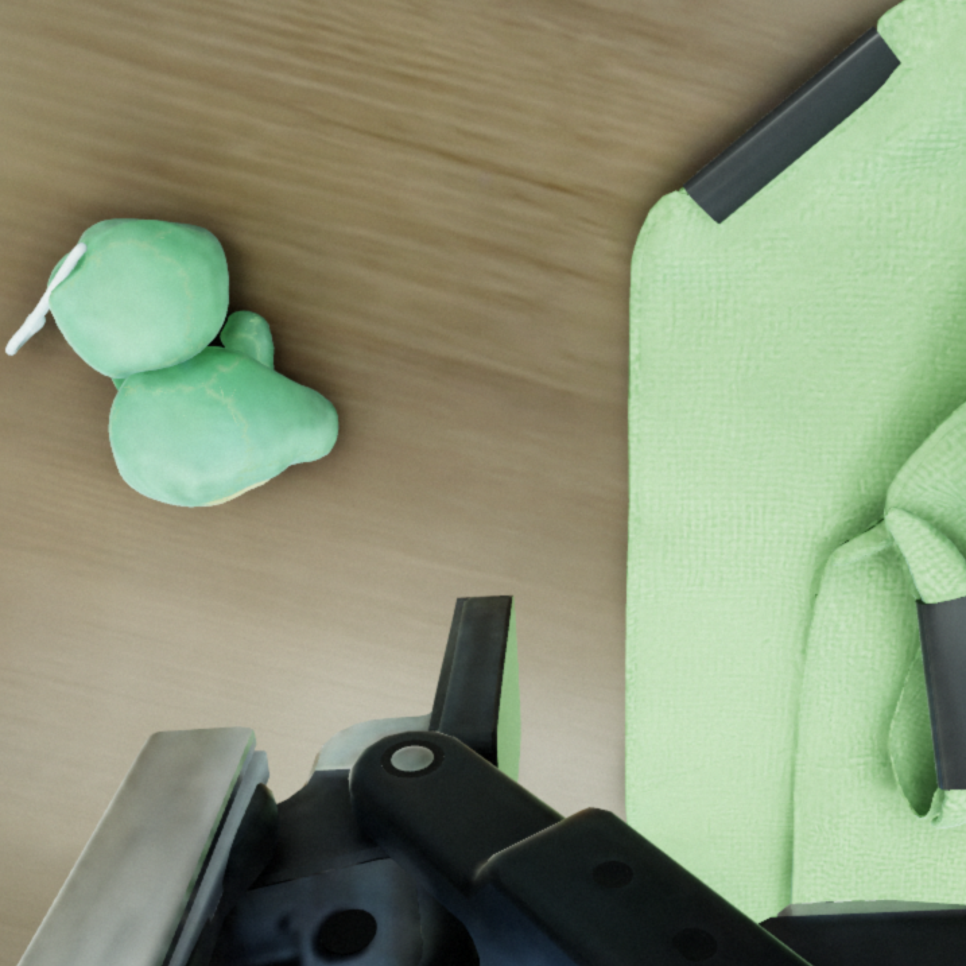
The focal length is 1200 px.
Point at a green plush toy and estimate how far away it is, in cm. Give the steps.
Pixel: (147, 270)
Opposite edges: (71, 251), (277, 475)
Apparent size = √((277 − 71)² + (475 − 251)²) = 304 px
Actual size ≈ 6.4 cm
Depth = focal length × actual size / apparent size = 1200 × 6.4 / 304 = 25.3 cm
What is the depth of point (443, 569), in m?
0.309
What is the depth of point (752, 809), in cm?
33.7
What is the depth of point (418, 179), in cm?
26.4
